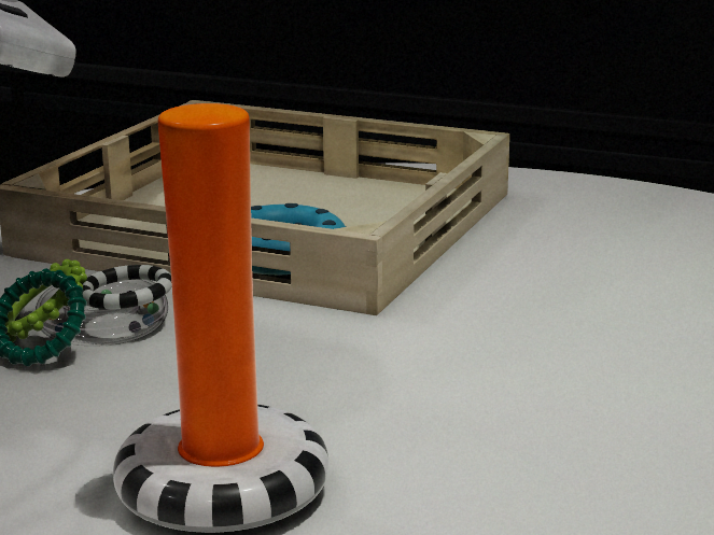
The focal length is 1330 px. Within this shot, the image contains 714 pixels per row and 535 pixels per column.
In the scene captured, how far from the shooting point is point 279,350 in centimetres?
82.3

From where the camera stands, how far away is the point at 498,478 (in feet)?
2.211

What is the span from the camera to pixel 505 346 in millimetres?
826

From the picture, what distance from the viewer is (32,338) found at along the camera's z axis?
84.3 cm

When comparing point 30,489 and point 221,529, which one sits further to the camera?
point 30,489

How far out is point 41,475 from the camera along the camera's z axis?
682 mm

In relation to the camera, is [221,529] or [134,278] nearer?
[221,529]

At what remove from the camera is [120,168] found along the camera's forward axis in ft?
3.561

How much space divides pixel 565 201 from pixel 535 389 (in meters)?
0.356

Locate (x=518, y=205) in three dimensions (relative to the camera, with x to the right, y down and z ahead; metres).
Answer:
(0.132, -0.051, 1.088)

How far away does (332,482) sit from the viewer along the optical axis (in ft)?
2.203

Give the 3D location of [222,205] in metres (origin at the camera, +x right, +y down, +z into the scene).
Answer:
(-0.060, -0.028, 0.595)

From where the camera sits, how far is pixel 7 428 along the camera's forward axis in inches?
28.71

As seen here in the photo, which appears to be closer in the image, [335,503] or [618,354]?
[335,503]

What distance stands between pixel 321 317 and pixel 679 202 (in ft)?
1.220

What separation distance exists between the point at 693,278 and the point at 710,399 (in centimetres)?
19.3

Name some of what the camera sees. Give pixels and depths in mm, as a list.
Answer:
- dark green ring (42,277): 818 mm
- orange post (264,469): 630 mm
- striped ring (119,271): 868 mm
- wooden tray (381,258): 864 mm

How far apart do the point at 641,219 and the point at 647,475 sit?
1.350ft
